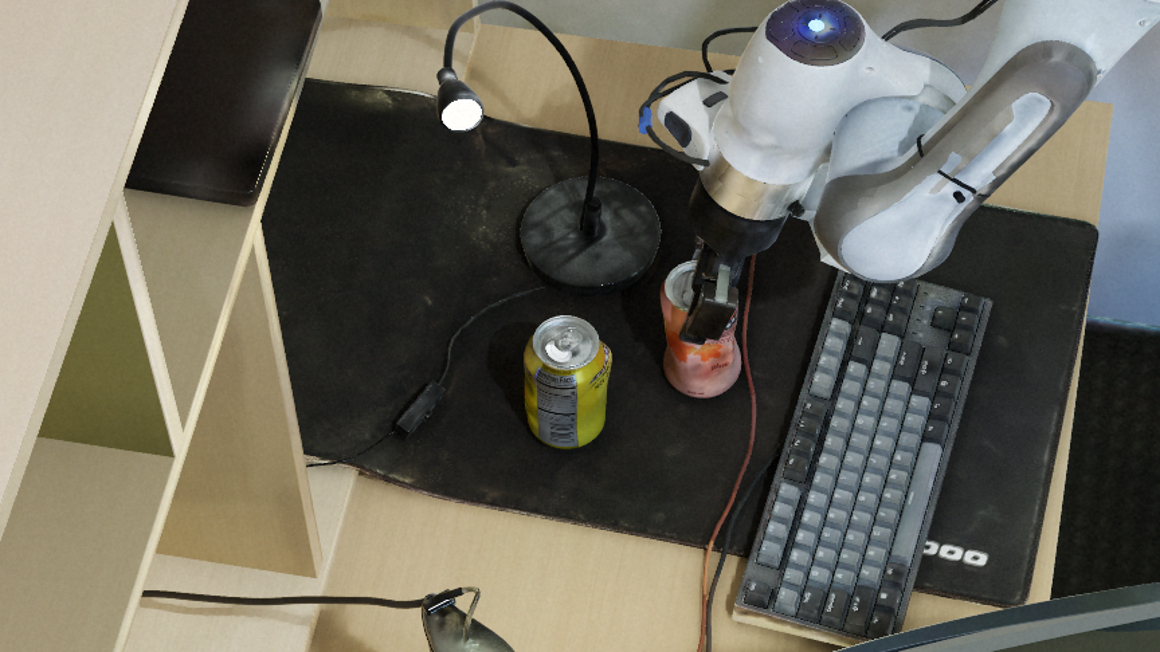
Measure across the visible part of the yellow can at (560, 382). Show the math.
True size ≈ 6.8 cm
Opposite edges: (524, 382), (607, 382)
Size in pixels = 607 - 524 = 83 px
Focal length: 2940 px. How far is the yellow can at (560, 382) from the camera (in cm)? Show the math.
Distance from the camera = focal length · true size / size in pixels = 2940 · 6.8 / 83 = 240.9 cm
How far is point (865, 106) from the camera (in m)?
2.148
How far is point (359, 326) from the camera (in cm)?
251.1
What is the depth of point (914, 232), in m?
2.098
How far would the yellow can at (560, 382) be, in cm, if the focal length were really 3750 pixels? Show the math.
Distance from the camera = focal length · true size / size in pixels = 3750 · 6.8 / 83 = 307.2 cm
